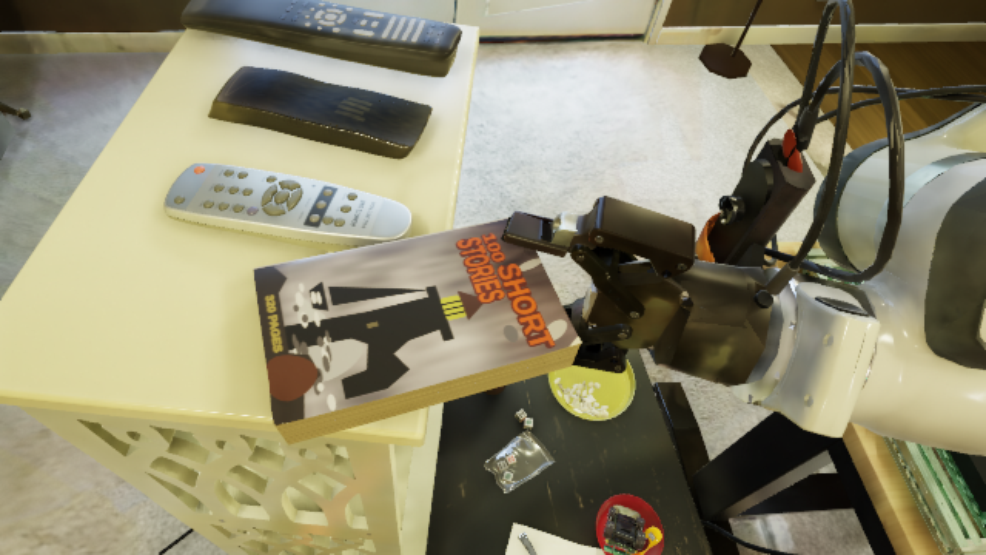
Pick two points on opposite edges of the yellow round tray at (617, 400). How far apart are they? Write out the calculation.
Physical span ≈ 16.8 cm
Opposite edges: (554, 395), (634, 389)
Span in the image = √((634 - 554)² + (395 - 389)²) = 80 px
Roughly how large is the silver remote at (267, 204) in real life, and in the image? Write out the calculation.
Physical span ≈ 16.7 cm
Opposite edges: (171, 186), (411, 233)
Span in the image = √((411 - 171)² + (233 - 186)²) = 245 px
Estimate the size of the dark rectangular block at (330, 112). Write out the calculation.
Physical span ≈ 15.7 cm
Opposite edges: (222, 88), (422, 133)
Span in the image = √((422 - 222)² + (133 - 88)²) = 205 px
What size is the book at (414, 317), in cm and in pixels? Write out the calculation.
Physical span ≈ 17.1 cm
Opposite edges: (265, 358), (551, 281)
Span in the image = √((551 - 265)² + (358 - 281)²) = 296 px
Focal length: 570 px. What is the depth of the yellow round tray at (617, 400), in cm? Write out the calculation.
Depth = focal length · physical span / span in the image = 570 · 16.8 / 80 = 119.7 cm
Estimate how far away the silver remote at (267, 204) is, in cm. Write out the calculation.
Depth = focal length · physical span / span in the image = 570 · 16.7 / 245 = 38.9 cm
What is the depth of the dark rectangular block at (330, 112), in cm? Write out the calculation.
Depth = focal length · physical span / span in the image = 570 · 15.7 / 205 = 43.7 cm
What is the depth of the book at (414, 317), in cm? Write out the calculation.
Depth = focal length · physical span / span in the image = 570 · 17.1 / 296 = 32.9 cm
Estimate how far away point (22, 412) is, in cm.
139.2
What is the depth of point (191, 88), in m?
0.462
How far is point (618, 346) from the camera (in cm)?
39.2
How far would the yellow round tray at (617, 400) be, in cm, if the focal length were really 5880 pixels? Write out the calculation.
Depth = focal length · physical span / span in the image = 5880 · 16.8 / 80 = 1234.8 cm
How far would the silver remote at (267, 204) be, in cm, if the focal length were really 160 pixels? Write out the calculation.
Depth = focal length · physical span / span in the image = 160 · 16.7 / 245 = 10.9 cm
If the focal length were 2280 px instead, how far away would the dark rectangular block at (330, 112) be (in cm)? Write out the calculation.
Depth = focal length · physical span / span in the image = 2280 · 15.7 / 205 = 174.6 cm
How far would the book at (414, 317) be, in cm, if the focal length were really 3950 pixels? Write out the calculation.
Depth = focal length · physical span / span in the image = 3950 · 17.1 / 296 = 228.2 cm
